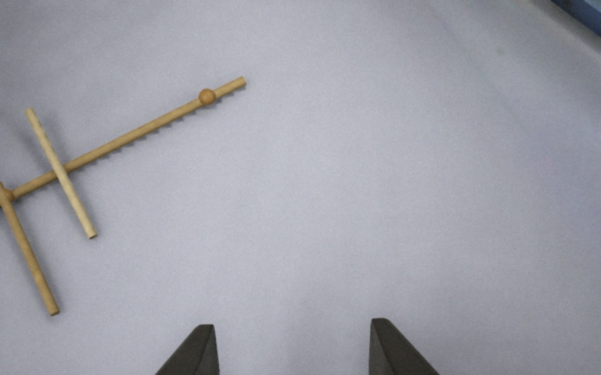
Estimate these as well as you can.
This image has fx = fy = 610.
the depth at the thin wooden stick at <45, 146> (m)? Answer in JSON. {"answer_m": 0.166}
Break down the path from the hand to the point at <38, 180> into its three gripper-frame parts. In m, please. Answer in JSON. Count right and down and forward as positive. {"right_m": -0.068, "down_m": -0.003, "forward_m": 0.061}
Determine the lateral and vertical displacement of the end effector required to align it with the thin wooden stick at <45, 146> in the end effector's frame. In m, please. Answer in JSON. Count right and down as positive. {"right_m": -0.066, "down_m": -0.011}
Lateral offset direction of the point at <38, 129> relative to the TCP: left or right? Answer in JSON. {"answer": "left"}
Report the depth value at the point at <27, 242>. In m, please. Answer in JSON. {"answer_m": 0.158}
